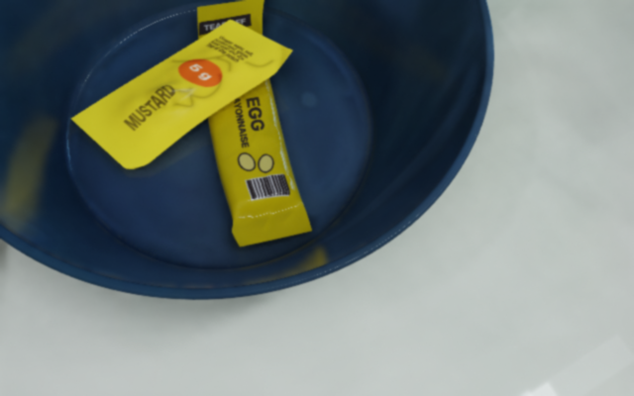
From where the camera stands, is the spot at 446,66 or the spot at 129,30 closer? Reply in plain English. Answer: The spot at 446,66 is closer.
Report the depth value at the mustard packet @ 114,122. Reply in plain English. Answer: The depth is 0.244 metres.
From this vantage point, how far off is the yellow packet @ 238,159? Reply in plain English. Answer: It's about 0.240 metres away.
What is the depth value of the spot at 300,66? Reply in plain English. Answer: It's about 0.268 metres away.
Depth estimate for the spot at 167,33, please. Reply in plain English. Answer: Estimated at 0.270 metres.
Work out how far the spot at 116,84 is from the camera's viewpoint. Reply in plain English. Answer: It's about 0.258 metres away.
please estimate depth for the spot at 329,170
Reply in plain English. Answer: About 0.250 metres from the camera.
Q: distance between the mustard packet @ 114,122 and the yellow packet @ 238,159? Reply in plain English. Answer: About 0.050 metres apart.
